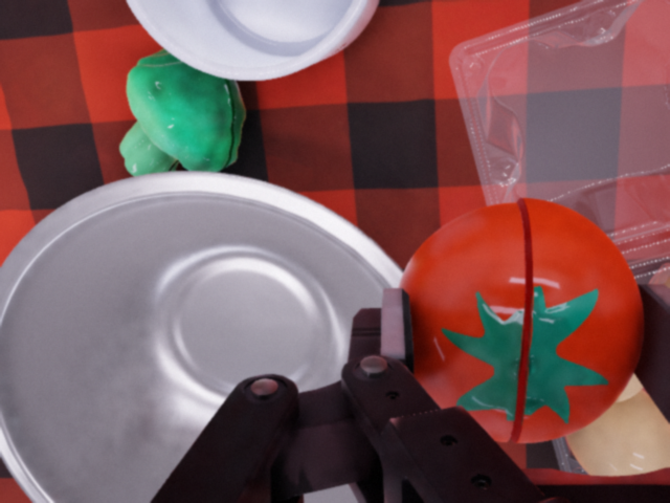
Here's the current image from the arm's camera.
Input: What is the depth value of the spot at pixel (75, 375)?
Output: 13 in
Input: What is the depth value of the spot at pixel (32, 309)?
Output: 11 in
Input: What is the depth value of the spot at pixel (394, 34)?
Output: 11 in
